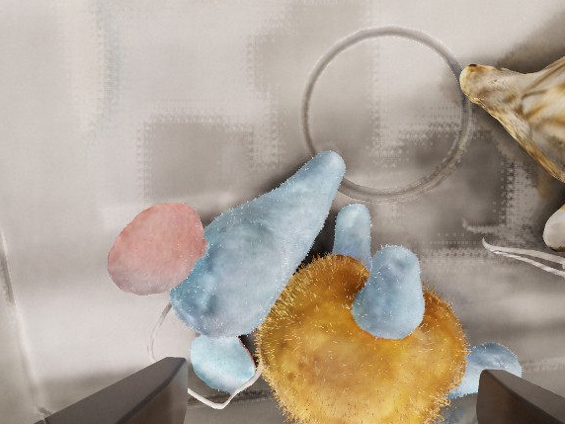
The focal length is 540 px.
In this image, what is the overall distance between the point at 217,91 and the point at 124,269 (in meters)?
0.058

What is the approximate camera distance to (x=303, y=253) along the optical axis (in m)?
0.120

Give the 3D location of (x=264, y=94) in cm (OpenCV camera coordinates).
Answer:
(-0.4, -2.8, 13.2)

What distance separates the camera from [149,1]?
0.129m

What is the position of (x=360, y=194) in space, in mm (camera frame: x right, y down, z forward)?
(19, -4, 136)

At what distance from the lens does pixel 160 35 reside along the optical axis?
5.12 inches

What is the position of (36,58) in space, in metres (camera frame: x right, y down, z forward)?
(-0.059, -0.037, 0.132)

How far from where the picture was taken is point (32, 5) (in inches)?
5.10

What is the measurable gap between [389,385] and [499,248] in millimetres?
48

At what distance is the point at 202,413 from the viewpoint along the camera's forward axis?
0.143 meters

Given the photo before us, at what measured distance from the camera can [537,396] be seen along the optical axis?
8.8 centimetres

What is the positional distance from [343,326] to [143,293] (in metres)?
0.038

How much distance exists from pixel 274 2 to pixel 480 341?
0.100 metres

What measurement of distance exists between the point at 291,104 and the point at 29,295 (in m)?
0.085

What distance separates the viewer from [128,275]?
0.090 metres

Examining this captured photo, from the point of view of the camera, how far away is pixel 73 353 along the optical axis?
14.6cm

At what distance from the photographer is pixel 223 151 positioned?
0.135 metres

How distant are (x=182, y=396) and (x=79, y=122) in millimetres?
73
